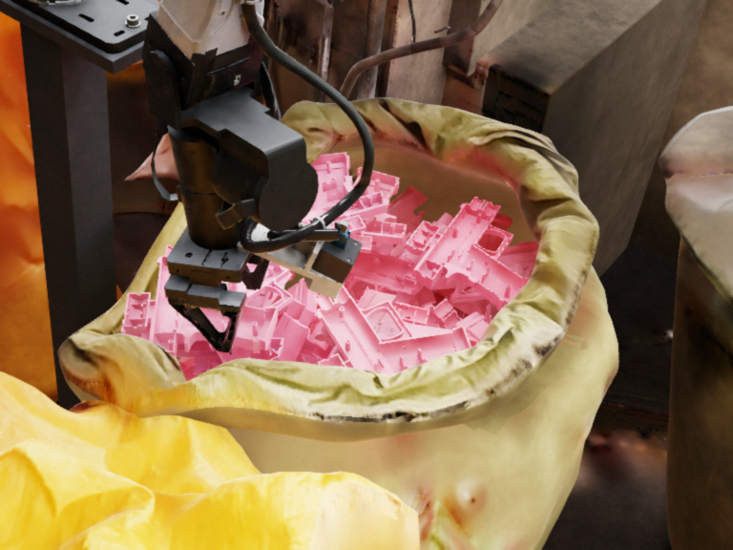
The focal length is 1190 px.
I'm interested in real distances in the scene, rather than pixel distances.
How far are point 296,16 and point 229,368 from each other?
2.051ft

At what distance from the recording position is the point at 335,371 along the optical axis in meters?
0.959

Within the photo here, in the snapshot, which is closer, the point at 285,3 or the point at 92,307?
the point at 92,307

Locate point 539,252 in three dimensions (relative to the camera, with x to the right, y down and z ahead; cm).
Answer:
(15.9, -2.1, 109.3)

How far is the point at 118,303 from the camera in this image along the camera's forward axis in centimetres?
110.1

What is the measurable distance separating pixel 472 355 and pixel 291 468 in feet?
0.582

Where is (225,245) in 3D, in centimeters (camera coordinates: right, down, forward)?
(-11.3, -2.3, 95.4)

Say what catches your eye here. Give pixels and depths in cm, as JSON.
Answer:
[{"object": "bent tube", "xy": [464, 36], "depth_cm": 121.7}]

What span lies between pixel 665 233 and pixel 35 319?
112.5 centimetres

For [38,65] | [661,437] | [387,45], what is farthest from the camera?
[661,437]

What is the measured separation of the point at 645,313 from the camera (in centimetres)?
207.9

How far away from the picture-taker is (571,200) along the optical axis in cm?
113.8

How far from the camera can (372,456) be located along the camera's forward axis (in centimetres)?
99.2

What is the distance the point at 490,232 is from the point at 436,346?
21.2 centimetres

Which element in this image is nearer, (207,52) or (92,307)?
(207,52)

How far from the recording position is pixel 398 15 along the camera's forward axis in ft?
4.404

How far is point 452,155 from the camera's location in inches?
49.24

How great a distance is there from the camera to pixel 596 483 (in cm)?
178.7
